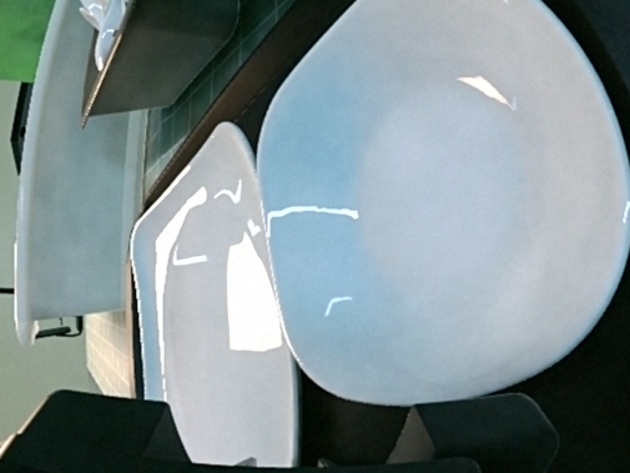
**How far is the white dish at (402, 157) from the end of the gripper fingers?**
127 mm

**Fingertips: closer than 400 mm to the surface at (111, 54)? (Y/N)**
Y

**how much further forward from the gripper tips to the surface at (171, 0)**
154 mm

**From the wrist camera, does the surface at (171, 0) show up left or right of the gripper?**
left

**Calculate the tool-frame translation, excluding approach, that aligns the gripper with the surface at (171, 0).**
left: 80 mm, up: 215 mm

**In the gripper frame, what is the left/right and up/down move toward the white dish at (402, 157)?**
right: 38 mm, up: 117 mm

